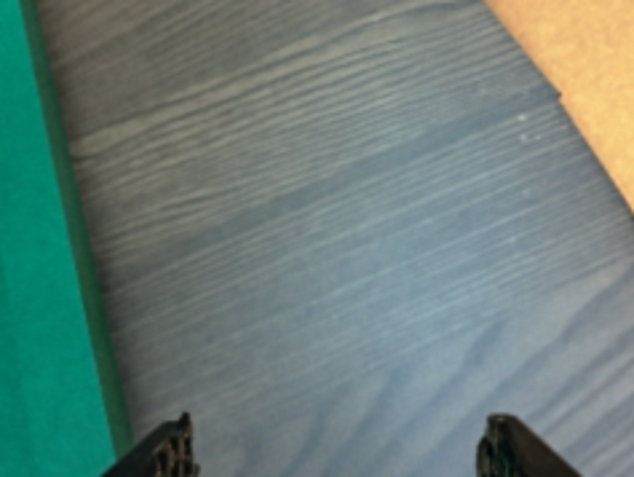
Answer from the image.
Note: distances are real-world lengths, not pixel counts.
how far point (159, 253) from point (137, 205)
around 2.6cm

If you stretched a string from point (314, 357) straight to point (36, 314), how long would it be?
around 11.3cm

distance from camera to point (137, 205)?
around 28.6cm

depth from camera for point (584, 317)
around 26.6cm

Looking at this photo, what's the depth of point (375, 167)?
around 28.9cm

Hey, which is nearer the camera, point (36, 314) or point (314, 357)?
point (36, 314)

